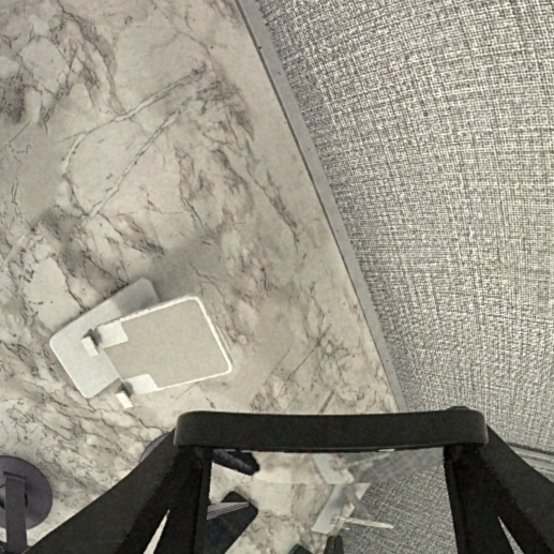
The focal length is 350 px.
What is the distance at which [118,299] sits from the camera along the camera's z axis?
29.1cm

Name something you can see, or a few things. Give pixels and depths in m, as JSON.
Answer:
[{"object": "white phone stand", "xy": [149, 344], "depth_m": 0.232}, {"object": "purple round phone stand", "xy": [4, 479], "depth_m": 0.207}]

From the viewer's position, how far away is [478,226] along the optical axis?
387 mm

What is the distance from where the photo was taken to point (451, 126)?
0.337 meters

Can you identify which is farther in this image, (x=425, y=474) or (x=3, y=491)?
(x=425, y=474)

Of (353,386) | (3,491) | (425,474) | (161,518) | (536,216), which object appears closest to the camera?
(161,518)

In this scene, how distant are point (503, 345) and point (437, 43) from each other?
0.447m

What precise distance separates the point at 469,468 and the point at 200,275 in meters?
0.317

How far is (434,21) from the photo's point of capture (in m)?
0.272

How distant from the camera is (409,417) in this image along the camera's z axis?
0.059 m

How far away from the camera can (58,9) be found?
0.707 ft

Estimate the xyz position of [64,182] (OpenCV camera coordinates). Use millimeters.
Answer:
(-185, -82, 256)

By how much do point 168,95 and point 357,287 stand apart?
40.0cm

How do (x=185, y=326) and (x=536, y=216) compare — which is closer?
(x=185, y=326)

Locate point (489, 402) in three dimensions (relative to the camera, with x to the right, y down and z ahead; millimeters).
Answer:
(404, 242, 550)

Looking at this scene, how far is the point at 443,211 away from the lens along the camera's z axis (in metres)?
0.411

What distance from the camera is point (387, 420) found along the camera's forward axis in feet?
0.196

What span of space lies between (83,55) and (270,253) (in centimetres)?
30.3
